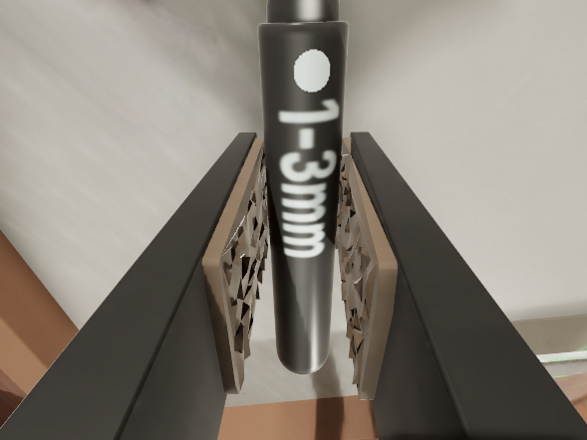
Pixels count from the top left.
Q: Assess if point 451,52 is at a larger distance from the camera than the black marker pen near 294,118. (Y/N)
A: Y
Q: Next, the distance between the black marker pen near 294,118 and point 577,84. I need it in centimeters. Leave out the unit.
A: 8.4
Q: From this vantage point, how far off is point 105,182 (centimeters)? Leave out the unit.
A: 10.7
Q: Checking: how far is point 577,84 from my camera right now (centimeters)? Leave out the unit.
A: 8.9
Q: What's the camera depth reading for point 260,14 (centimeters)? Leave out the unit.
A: 8.2
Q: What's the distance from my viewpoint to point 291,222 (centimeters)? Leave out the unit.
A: 6.9
